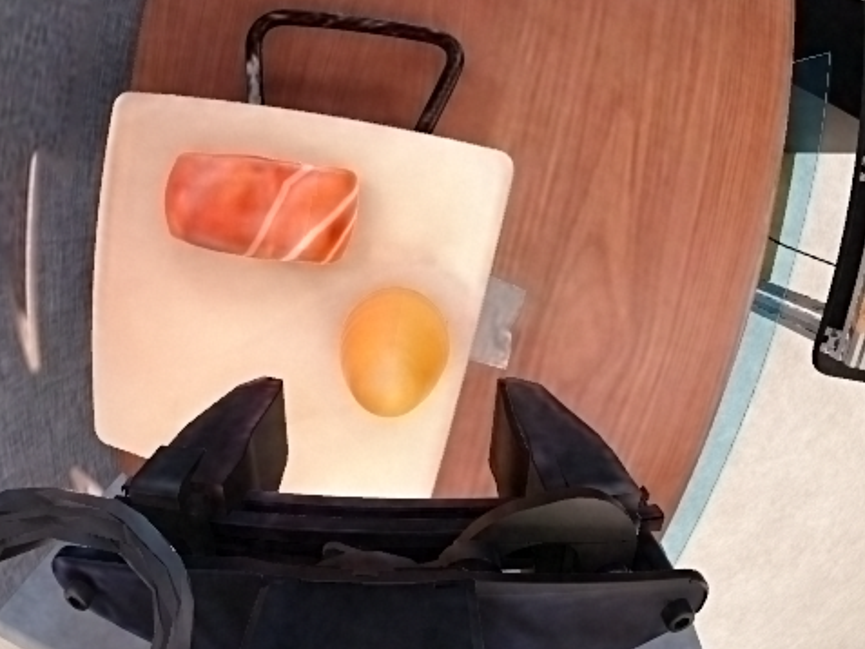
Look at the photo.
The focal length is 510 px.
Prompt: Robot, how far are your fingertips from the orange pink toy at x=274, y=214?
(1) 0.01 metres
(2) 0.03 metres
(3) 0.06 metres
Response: 3

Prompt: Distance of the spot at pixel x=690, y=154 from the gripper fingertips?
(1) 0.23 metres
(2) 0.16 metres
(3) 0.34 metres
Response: 1

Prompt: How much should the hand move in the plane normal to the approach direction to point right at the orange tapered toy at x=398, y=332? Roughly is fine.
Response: 0.00 metres right and 0.02 metres up

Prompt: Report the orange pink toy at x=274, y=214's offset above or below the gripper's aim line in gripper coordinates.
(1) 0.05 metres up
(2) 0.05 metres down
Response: 1

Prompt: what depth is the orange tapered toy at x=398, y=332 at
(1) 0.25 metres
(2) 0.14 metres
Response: 2

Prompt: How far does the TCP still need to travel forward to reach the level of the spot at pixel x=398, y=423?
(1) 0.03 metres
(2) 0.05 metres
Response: 2

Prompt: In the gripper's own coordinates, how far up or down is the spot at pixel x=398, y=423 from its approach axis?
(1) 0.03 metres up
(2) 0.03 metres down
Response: 2

